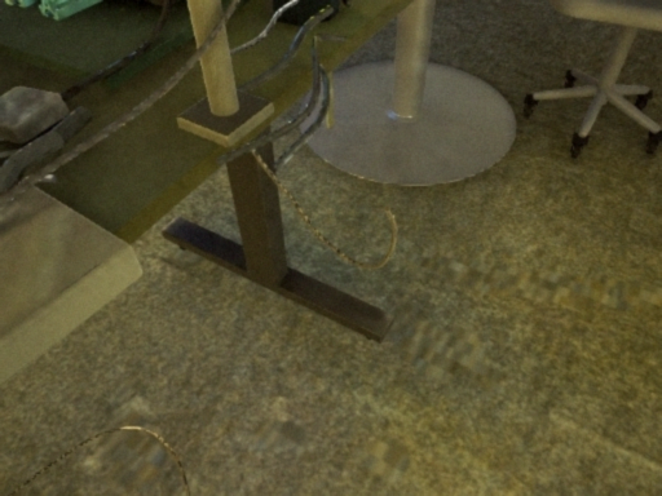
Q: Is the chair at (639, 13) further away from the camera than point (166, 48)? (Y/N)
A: Y
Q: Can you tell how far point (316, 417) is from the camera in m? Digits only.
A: 1.079
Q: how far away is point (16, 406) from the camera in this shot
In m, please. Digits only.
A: 1.106
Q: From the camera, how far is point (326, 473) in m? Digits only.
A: 1.005
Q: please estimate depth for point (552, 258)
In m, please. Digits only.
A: 1.356
